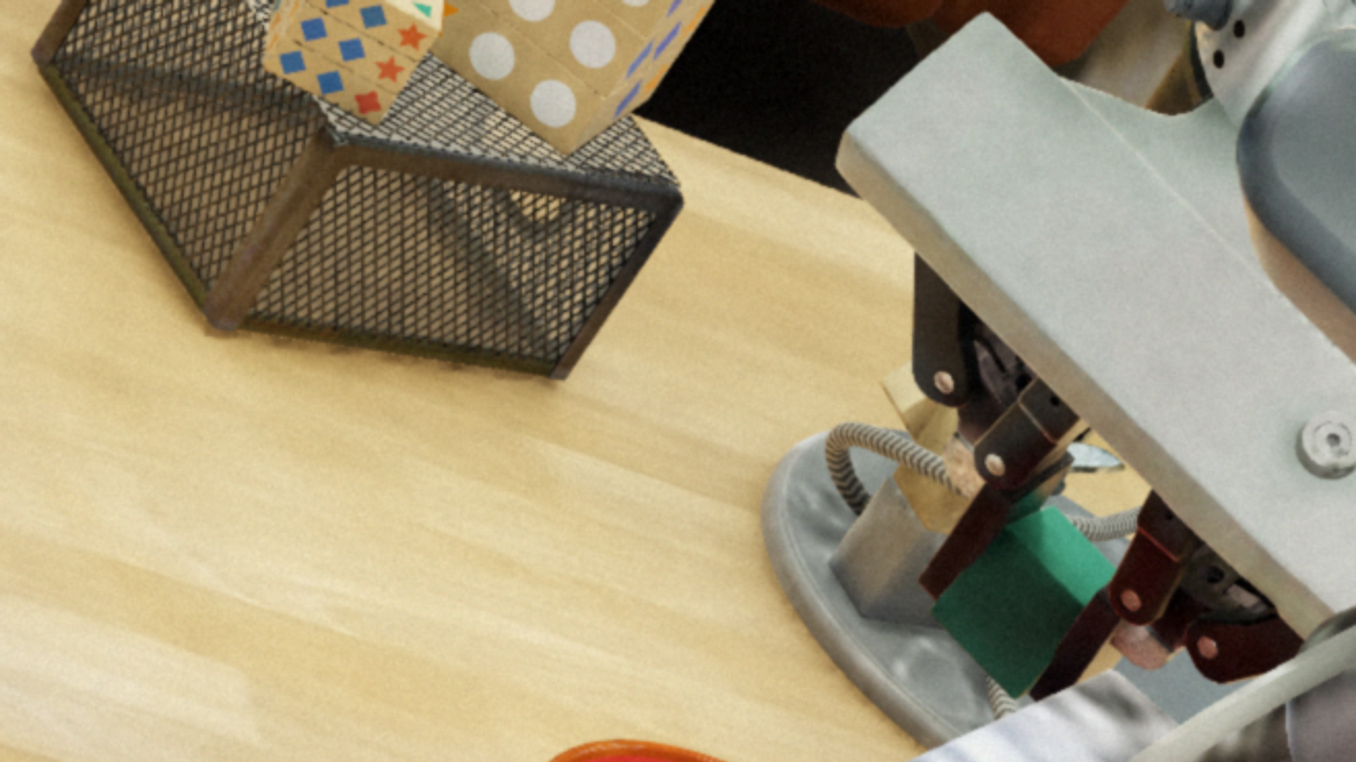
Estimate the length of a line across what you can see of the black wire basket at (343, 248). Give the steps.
Real size ≈ 13.9 cm
Opposite edges: (60, 105), (627, 287)
Size in the image = sqrt((627 - 60)^2 + (287 - 105)^2) = 595 px
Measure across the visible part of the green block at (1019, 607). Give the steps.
Real size ≈ 3.5 cm
Opposite edges: (971, 656), (1087, 540)
Size in the image = sqrt((1087 - 971)^2 + (656 - 540)^2) = 164 px
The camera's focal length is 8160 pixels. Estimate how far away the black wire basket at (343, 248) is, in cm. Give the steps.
Distance from the camera = focal length * real size / size in the image = 8160 * 13.9 / 595 = 190.6 cm
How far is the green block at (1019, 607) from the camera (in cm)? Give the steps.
Distance from the camera = focal length * real size / size in the image = 8160 * 3.5 / 164 = 174.1 cm
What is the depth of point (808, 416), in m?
2.010
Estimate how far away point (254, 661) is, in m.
1.769
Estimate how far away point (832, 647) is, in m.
1.917
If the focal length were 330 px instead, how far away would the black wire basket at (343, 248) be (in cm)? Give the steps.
Distance from the camera = focal length * real size / size in the image = 330 * 13.9 / 595 = 7.7 cm
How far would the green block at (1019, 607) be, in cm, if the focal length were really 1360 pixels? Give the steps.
Distance from the camera = focal length * real size / size in the image = 1360 * 3.5 / 164 = 29.0 cm
